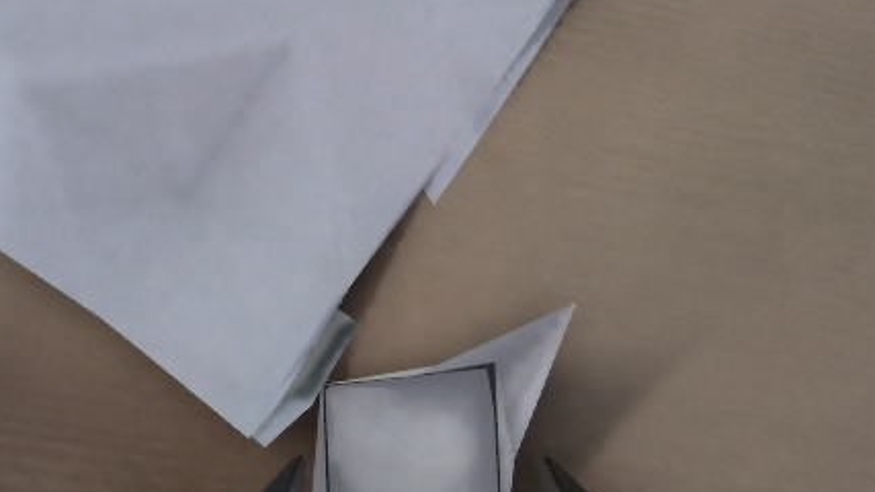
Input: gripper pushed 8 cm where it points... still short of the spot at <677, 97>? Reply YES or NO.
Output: NO.
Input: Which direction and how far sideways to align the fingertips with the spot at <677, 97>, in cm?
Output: Right 7.3 cm.
